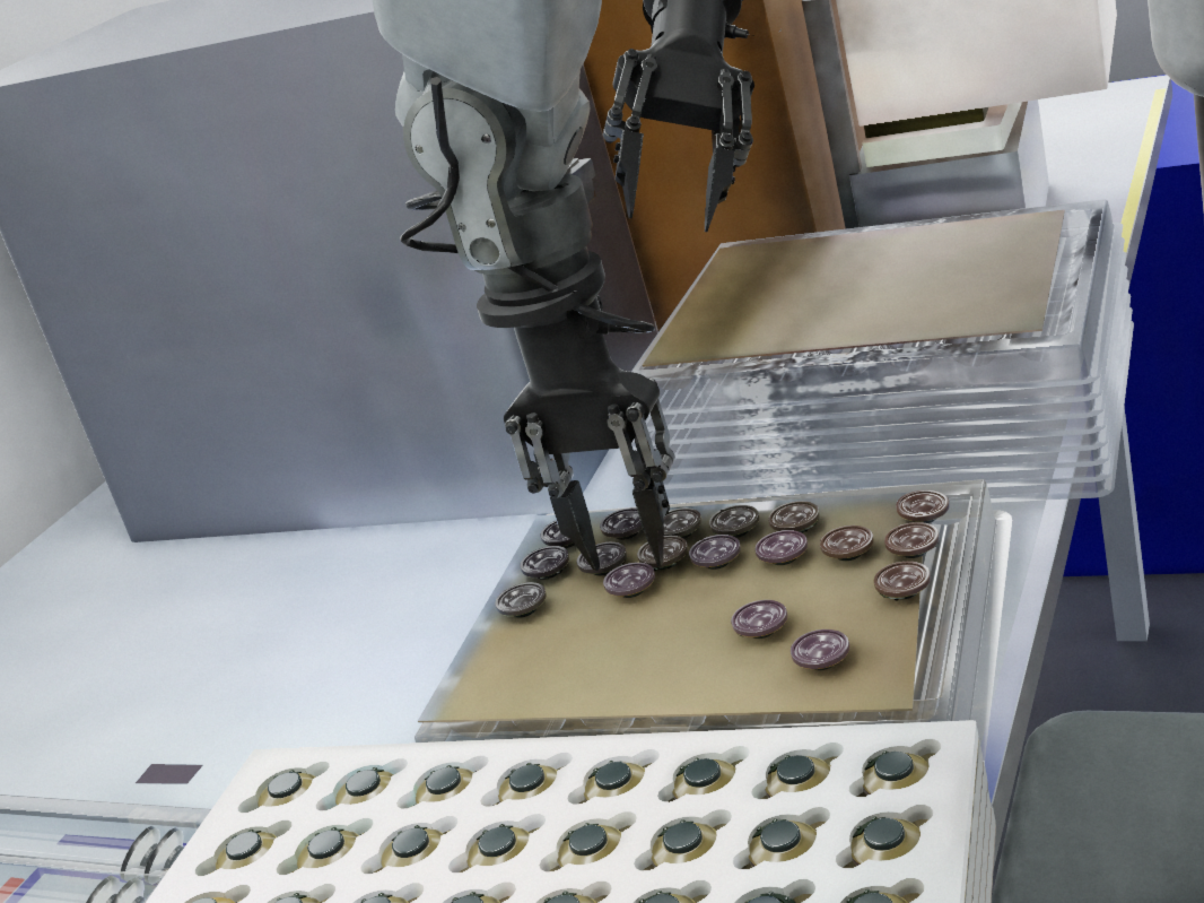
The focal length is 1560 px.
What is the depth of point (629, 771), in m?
0.764
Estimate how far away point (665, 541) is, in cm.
100.6
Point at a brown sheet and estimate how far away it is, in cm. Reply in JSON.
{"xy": [875, 310], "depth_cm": 109.5}
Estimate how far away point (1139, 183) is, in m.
1.496
